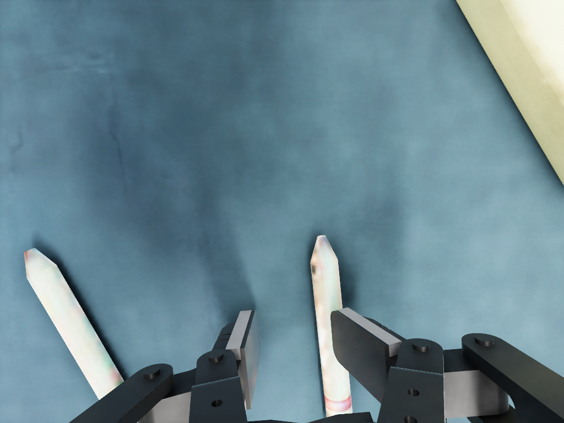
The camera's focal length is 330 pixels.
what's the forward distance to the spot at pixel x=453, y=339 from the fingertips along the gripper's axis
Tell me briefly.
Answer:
Looks like 11 millimetres.
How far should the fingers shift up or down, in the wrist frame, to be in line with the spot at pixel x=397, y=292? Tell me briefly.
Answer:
Jog 15 millimetres up.
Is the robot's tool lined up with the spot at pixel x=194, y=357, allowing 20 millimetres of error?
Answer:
No
